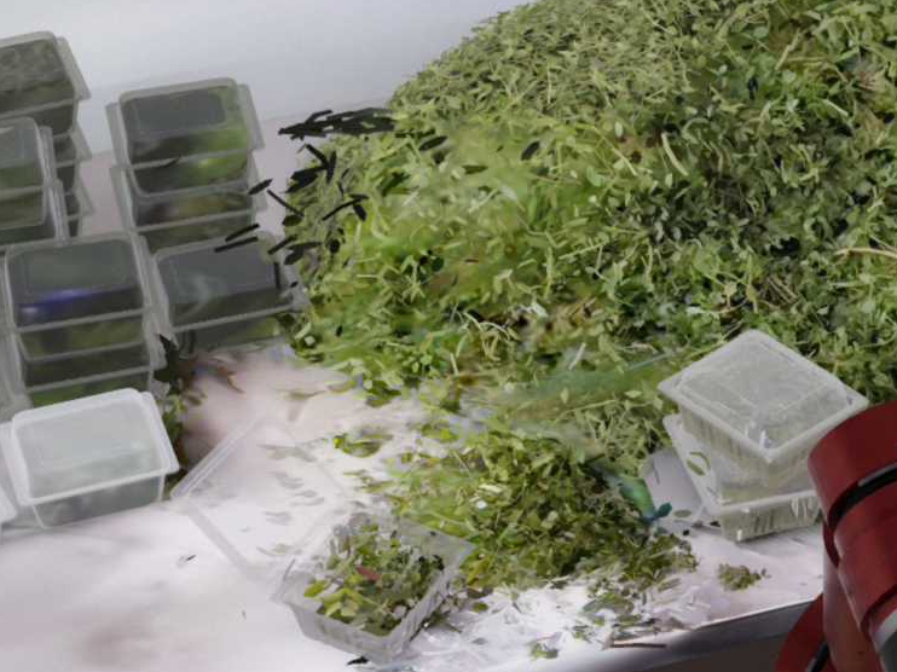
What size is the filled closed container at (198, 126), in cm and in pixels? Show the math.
Physical size ≈ 13.0 cm
Opposite edges: (113, 147), (259, 125)
Size in the image = √((259 − 113)² + (147 − 125)²) = 148 px
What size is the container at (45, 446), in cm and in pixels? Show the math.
Physical size ≈ 12.9 cm
Opposite edges: (11, 476), (169, 439)
Size in the image = √((169 − 11)² + (476 − 439)²) = 162 px
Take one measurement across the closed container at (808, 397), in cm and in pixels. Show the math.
Physical size ≈ 10.0 cm
Opposite edges: (722, 455), (793, 351)
Size in the image = √((793 − 722)² + (455 − 351)²) = 126 px
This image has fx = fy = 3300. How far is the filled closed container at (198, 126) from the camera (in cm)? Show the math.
Depth = focal length × physical size / size in the image = 3300 × 13.0 / 148 = 289.9 cm
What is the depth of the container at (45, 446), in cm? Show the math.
Depth = focal length × physical size / size in the image = 3300 × 12.9 / 162 = 262.8 cm
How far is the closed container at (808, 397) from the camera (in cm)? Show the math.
Depth = focal length × physical size / size in the image = 3300 × 10.0 / 126 = 261.9 cm
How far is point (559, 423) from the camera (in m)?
2.722
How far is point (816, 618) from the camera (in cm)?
217.5
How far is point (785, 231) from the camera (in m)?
2.788
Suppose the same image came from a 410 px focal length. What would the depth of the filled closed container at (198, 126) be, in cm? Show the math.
Depth = focal length × physical size / size in the image = 410 × 13.0 / 148 = 36.0 cm
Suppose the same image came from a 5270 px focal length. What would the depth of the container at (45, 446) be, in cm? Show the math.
Depth = focal length × physical size / size in the image = 5270 × 12.9 / 162 = 419.6 cm
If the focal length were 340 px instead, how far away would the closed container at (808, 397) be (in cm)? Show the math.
Depth = focal length × physical size / size in the image = 340 × 10.0 / 126 = 27.0 cm
